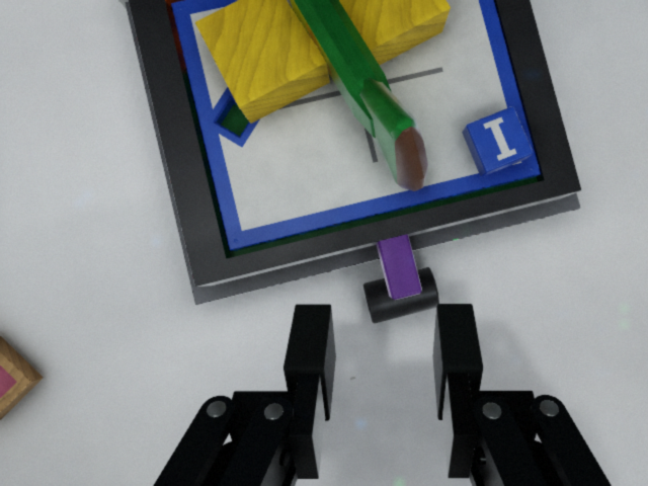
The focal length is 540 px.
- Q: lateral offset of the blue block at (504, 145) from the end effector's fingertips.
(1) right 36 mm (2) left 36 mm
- (1)
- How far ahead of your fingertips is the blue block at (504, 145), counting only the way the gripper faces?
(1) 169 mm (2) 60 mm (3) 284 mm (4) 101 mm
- (2)
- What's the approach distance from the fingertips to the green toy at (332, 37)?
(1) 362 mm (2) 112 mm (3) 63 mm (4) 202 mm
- (3)
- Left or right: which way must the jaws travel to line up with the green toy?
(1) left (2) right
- (1)
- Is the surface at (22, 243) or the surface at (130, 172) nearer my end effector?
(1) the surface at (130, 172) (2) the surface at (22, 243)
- (1)
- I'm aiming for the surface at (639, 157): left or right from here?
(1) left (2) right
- (2)
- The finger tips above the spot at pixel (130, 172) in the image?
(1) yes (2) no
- (2)
